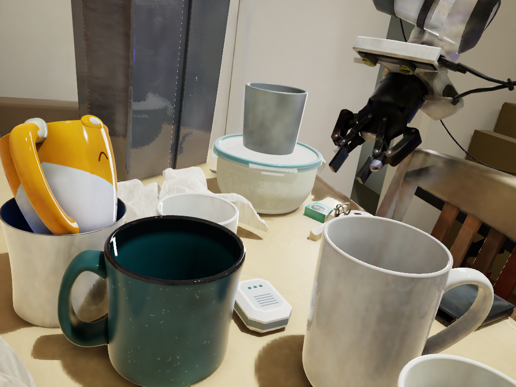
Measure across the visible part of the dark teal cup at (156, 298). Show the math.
True span ≈ 12.2 cm
Edges: (61, 280), (232, 314)
Apparent span = √((232 - 61)² + (314 - 280)²) = 174 px
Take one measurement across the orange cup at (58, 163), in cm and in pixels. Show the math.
True span ≈ 8.5 cm
Edges: (54, 121), (65, 234)
Apparent span = √((65 - 54)² + (234 - 121)²) = 114 px
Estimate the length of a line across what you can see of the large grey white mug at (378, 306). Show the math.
True span ≈ 12.7 cm
Edges: (310, 296), (481, 323)
Apparent span = √((481 - 310)² + (323 - 296)²) = 173 px
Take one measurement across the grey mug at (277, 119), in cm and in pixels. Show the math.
True span ≈ 8.2 cm
Edges: (243, 115), (301, 122)
Apparent span = √((301 - 243)² + (122 - 115)²) = 58 px
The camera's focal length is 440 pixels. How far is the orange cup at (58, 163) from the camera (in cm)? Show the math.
Depth = focal length · true span / apparent span = 440 · 8.5 / 114 = 32.8 cm
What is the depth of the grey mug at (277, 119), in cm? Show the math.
Depth = focal length · true span / apparent span = 440 · 8.2 / 58 = 62.2 cm
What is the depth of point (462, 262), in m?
0.727
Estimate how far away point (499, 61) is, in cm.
205.8
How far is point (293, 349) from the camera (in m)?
0.369
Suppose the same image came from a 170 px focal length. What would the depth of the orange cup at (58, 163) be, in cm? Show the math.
Depth = focal length · true span / apparent span = 170 · 8.5 / 114 = 12.7 cm
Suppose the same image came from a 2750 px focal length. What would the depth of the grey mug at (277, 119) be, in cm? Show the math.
Depth = focal length · true span / apparent span = 2750 · 8.2 / 58 = 388.8 cm
